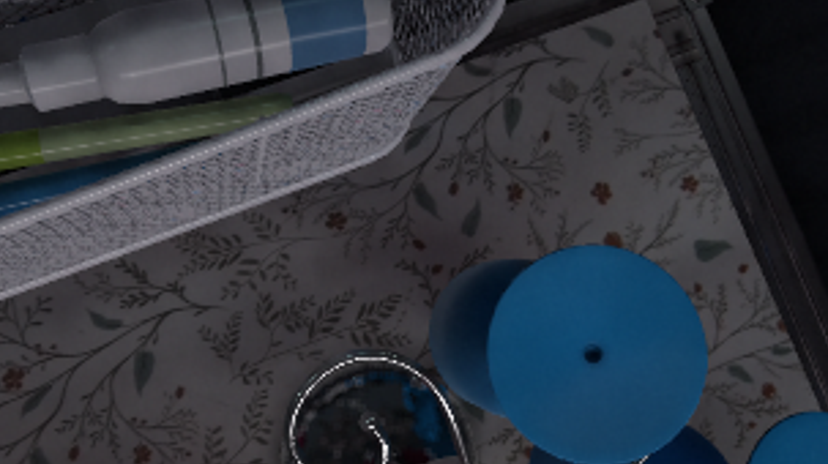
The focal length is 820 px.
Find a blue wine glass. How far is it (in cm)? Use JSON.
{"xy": [561, 367], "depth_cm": 28.7}
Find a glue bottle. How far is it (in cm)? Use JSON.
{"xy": [348, 15], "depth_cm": 24.6}
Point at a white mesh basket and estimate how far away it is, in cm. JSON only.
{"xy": [20, 236], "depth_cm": 18.4}
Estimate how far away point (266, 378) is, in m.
0.609
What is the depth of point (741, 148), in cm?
72.0
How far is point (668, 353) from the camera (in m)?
0.284
